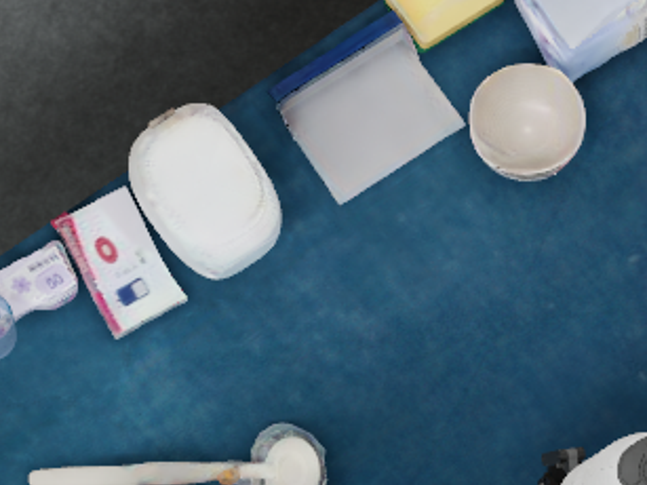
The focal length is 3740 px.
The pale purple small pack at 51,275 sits 3.73 meters from the camera.
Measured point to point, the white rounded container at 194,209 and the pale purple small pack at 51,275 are 0.17 meters apart.
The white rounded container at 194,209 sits 3.66 meters from the camera.
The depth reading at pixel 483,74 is 3.84 meters.
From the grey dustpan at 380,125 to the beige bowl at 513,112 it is 0.14 meters.
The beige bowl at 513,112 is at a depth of 3.81 meters.
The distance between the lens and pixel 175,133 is 3.68 meters.
